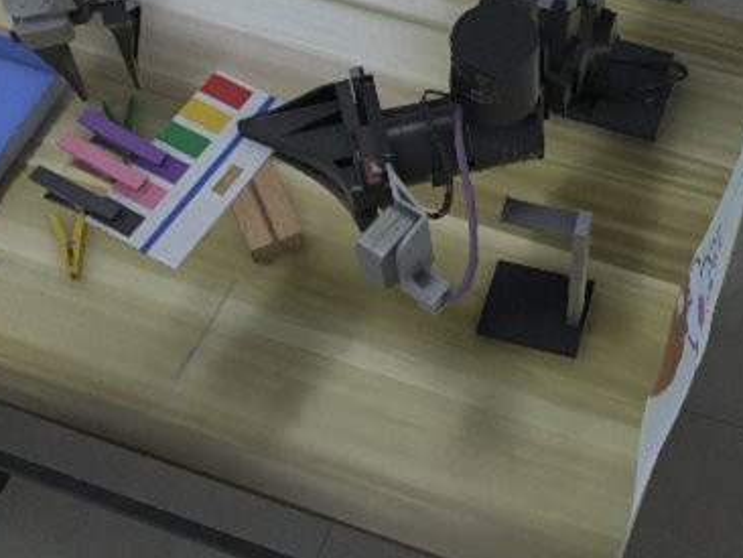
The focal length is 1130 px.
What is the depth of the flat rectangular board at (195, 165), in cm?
85.0
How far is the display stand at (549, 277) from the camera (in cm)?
100.7
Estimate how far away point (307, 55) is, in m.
1.132
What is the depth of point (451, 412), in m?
0.957
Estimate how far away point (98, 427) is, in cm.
95.0
